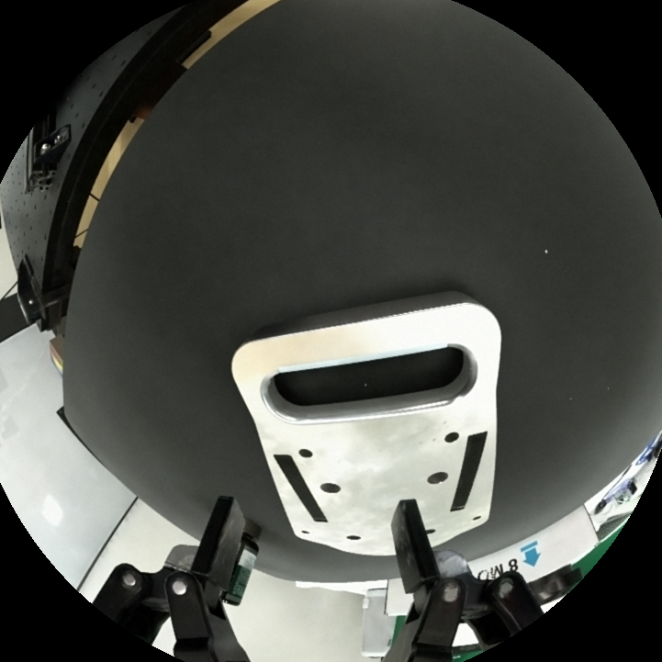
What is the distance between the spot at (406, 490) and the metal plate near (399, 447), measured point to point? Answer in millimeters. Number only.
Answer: 48
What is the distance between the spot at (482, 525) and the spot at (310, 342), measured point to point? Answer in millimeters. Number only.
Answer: 310
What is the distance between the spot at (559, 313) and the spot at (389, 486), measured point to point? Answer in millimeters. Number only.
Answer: 146
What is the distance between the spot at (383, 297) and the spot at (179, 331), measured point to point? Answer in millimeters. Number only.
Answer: 119
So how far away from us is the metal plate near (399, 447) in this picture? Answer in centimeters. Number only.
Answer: 11.7
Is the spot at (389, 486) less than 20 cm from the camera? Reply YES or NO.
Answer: YES
